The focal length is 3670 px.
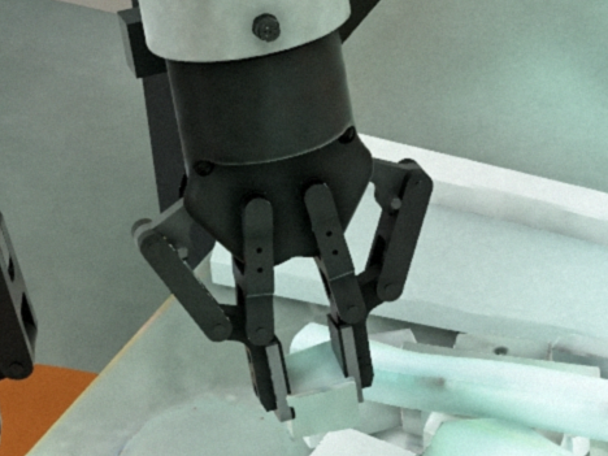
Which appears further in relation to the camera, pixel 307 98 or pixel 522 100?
pixel 522 100

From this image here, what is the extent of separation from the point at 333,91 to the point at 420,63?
451 mm

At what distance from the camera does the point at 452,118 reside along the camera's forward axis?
1.951 meters

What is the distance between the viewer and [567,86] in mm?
1966

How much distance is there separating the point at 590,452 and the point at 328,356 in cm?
16.7

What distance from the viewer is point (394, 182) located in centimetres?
159.1

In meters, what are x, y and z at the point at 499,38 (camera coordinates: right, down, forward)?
(0.107, -0.104, 2.009)

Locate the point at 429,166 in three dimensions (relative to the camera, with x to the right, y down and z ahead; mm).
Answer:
(64, -31, 1885)

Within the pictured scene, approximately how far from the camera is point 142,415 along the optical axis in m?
1.799

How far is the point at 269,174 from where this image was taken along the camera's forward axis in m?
1.571

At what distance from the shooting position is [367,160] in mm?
1579

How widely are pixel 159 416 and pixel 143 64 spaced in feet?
0.814

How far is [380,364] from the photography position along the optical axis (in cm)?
172.1

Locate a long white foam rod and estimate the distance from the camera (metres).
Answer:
(595, 400), 1.662 metres

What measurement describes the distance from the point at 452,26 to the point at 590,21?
7.6cm

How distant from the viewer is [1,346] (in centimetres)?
128.0
